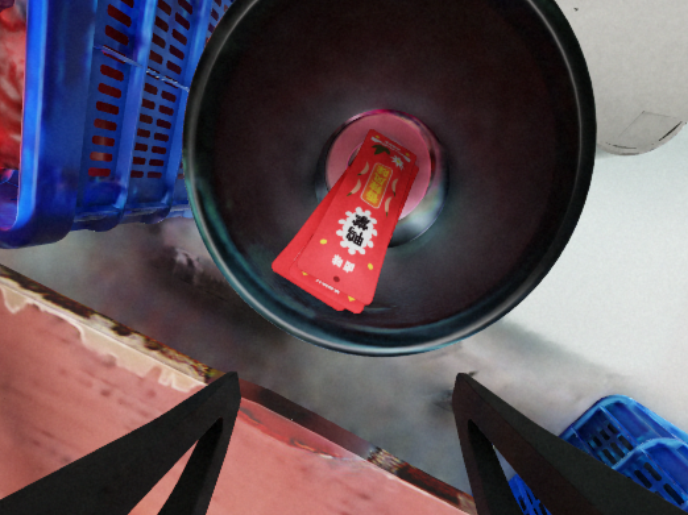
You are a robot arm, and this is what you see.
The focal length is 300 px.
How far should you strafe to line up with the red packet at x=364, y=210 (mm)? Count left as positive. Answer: -11
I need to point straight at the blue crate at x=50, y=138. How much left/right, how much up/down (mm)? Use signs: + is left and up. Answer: 297, 82
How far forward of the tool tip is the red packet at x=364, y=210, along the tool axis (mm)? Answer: 204
